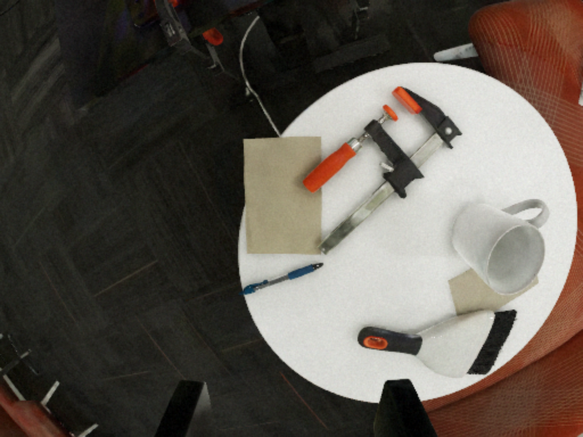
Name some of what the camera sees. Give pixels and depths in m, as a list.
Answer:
- brown paper (288,162): 0.392 m
- white brush (462,351): 0.401 m
- blue pen (272,282): 0.431 m
- white mug (476,235): 0.304 m
- bar clamp (396,182): 0.364 m

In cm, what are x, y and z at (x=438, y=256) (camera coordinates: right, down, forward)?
(22.0, 5.7, 39.9)

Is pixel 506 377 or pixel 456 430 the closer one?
pixel 456 430

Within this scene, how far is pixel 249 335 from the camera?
135.5 cm

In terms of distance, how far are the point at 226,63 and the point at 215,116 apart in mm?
221

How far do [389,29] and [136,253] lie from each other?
150.3 centimetres

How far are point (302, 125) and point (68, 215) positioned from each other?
1.56 meters

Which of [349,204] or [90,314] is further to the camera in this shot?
[90,314]

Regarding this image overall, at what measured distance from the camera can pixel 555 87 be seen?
507mm

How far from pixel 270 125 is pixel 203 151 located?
29.5 cm

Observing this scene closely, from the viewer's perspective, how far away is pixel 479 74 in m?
0.32

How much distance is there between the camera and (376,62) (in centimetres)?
96.9

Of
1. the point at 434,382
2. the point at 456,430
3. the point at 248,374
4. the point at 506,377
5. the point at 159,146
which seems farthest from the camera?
the point at 248,374

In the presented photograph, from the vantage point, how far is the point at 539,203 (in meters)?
0.28

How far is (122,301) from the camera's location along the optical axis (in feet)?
4.62

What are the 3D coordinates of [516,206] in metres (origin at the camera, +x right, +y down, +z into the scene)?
(0.302, -0.016, 0.316)

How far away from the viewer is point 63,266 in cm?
141.7

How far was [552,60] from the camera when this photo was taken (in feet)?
1.60
